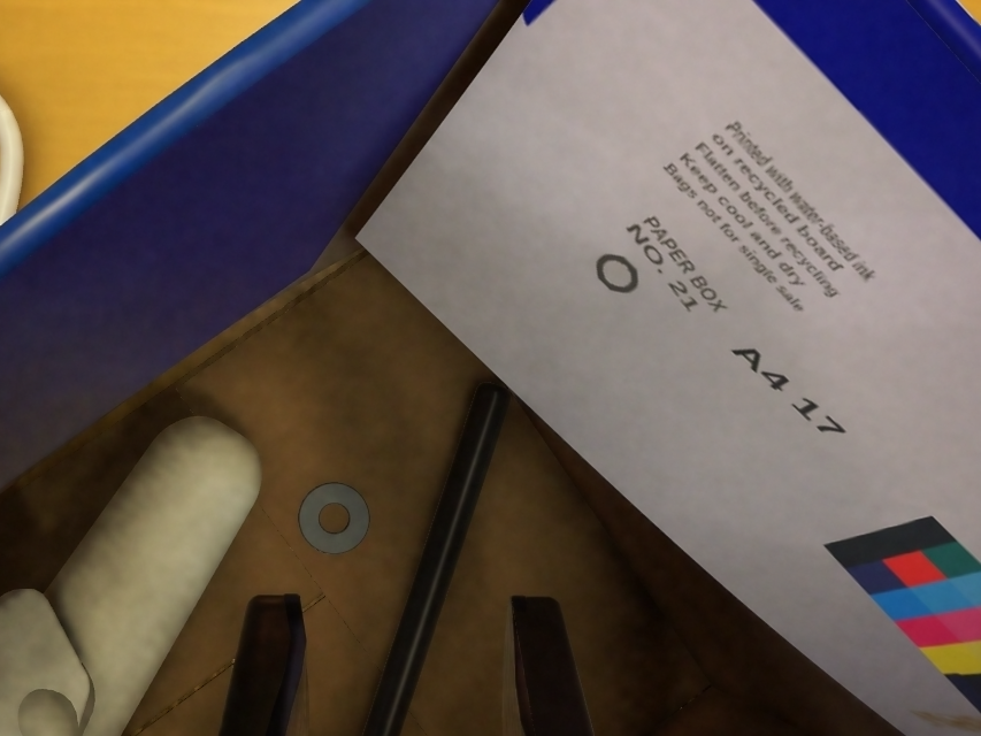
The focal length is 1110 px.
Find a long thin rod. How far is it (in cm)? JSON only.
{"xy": [461, 504], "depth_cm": 30.1}
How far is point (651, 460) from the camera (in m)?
0.133
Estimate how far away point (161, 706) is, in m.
0.304
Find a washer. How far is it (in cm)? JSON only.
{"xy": [354, 529], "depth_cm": 30.6}
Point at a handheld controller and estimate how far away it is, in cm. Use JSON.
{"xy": [82, 687], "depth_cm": 25.7}
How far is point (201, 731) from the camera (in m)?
0.305
